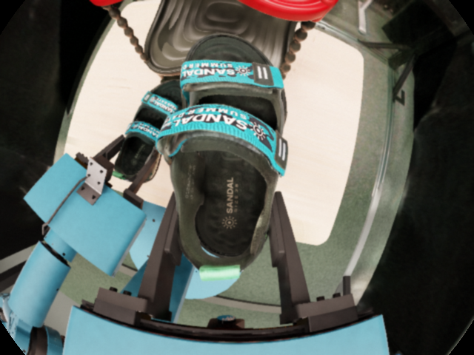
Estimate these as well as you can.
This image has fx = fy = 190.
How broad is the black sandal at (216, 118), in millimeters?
63
